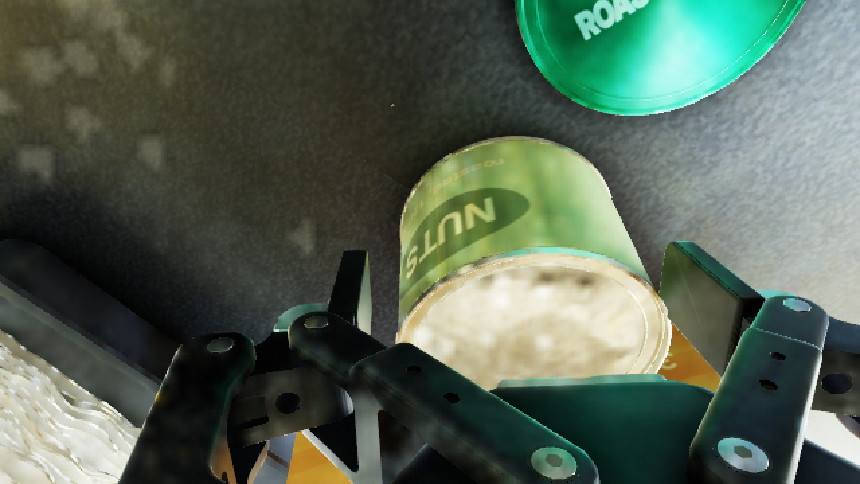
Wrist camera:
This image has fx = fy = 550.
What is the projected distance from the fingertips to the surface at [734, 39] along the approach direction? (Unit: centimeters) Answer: 2.1 centimeters
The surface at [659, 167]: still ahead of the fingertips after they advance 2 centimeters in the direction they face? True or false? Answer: true
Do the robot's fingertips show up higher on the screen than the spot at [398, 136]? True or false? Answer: false
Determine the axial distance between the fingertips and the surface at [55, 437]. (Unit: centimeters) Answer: 2.3 centimeters
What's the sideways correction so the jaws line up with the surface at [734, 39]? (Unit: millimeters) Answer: right: 70 millimeters
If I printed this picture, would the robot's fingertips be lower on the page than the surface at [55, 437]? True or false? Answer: false
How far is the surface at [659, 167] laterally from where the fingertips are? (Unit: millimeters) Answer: right: 62 millimeters
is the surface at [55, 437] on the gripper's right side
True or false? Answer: false
